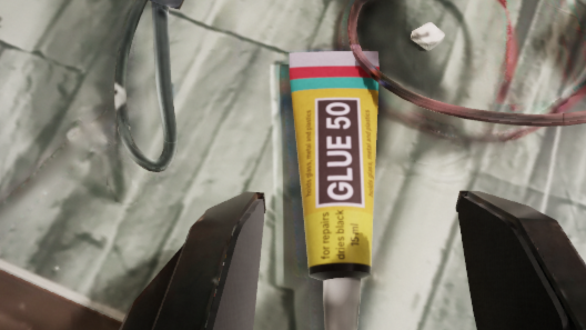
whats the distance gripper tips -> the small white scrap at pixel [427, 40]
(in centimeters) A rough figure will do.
9 centimetres
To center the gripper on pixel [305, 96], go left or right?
left
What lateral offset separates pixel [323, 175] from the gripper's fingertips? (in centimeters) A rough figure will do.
1 centimetre to the left
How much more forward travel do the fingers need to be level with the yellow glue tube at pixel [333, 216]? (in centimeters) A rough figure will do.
2 centimetres
